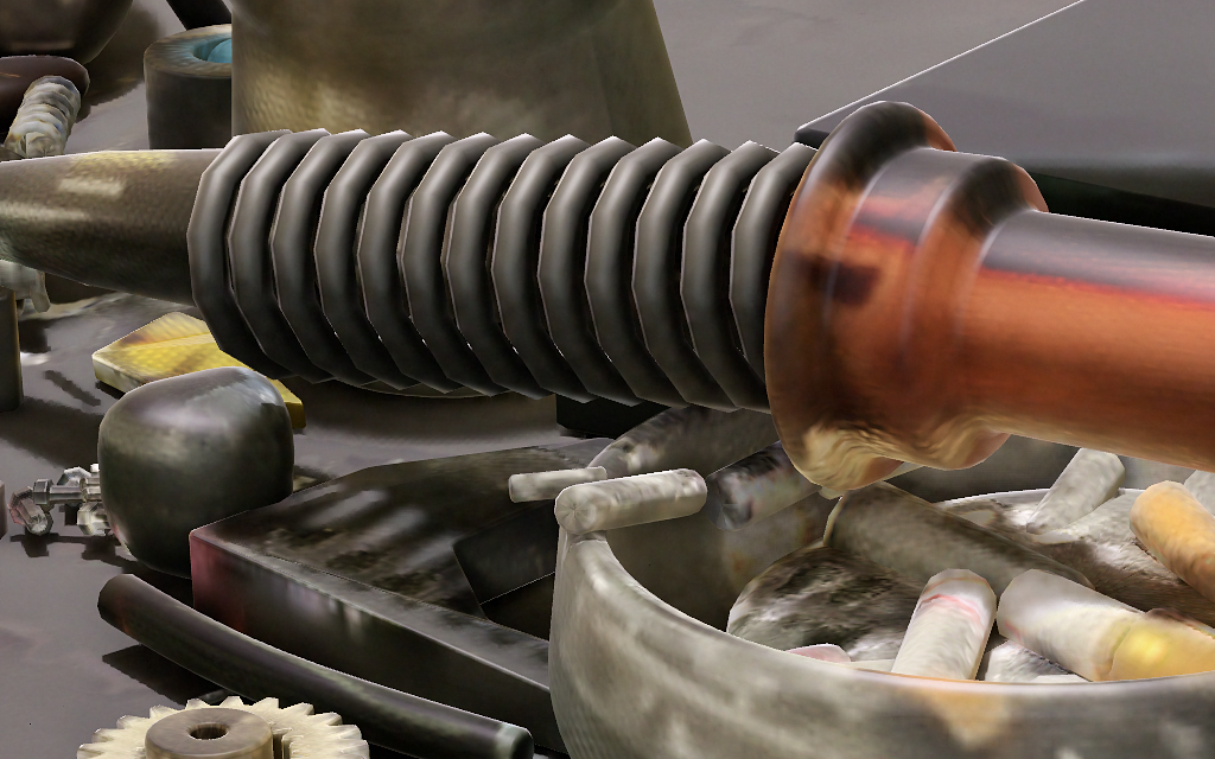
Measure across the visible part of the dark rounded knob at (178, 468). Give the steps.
Physical size: about 2.7 cm
Endpoints: (110, 527), (275, 387)
Apparent size = sqrt((275 - 110)^2 + (527 - 387)^2) = 216 px
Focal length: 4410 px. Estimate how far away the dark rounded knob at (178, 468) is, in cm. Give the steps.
Distance from the camera = focal length * physical size / apparent size = 4410 * 2.7 / 216 = 55.1 cm
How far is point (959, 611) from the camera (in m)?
0.472
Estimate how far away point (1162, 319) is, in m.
0.459
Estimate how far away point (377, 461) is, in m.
0.594
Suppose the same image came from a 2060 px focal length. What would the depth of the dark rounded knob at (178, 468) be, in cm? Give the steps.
Distance from the camera = focal length * physical size / apparent size = 2060 * 2.7 / 216 = 25.8 cm
